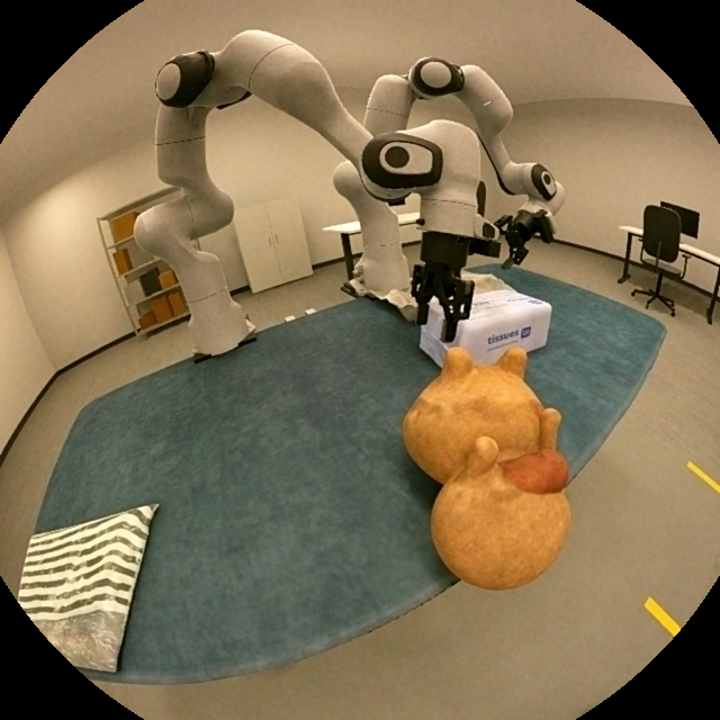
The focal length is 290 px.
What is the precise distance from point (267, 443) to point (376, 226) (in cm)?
60.1

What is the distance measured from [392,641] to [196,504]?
0.780 meters

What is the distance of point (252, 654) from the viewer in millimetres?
150

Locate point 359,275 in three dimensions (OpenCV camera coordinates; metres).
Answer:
(-0.002, -0.260, 0.860)

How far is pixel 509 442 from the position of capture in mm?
211

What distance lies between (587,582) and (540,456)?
3.272ft

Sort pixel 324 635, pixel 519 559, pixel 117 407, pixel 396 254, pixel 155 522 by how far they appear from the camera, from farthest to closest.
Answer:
1. pixel 396 254
2. pixel 117 407
3. pixel 155 522
4. pixel 324 635
5. pixel 519 559

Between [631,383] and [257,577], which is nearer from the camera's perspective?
[257,577]

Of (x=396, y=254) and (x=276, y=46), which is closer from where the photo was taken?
(x=276, y=46)

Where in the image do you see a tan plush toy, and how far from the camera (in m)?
(514, 468), 0.181 m

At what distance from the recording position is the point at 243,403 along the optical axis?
47.7cm

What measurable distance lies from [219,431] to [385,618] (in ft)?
1.190

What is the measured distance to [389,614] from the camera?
0.183 meters

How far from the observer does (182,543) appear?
0.251m

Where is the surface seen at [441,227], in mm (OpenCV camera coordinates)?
(113, -183, 362)

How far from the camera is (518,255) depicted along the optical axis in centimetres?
69.4

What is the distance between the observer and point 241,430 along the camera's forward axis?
41.8cm

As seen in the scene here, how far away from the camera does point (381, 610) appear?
18.8 centimetres
